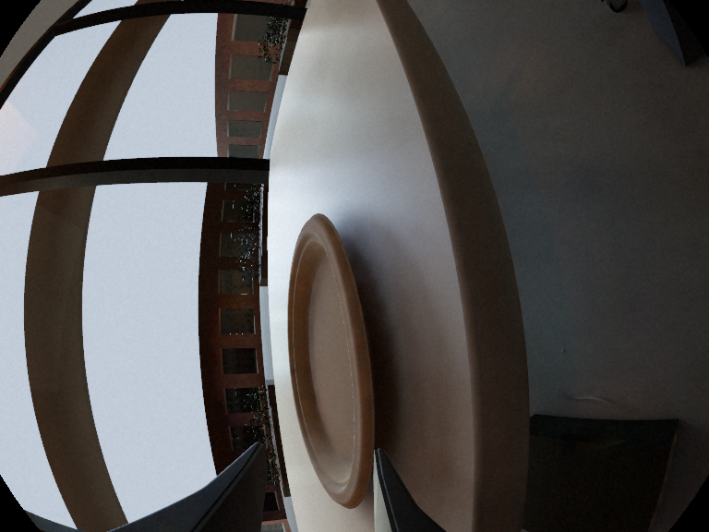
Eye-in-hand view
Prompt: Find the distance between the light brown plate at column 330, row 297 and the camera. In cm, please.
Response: 21.6

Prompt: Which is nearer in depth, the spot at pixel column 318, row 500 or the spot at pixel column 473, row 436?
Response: spot at pixel column 473, row 436

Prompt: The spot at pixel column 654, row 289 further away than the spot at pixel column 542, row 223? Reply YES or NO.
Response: NO.

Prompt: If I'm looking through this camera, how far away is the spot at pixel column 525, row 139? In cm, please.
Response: 76.5

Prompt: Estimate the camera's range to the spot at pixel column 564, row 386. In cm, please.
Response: 62.8

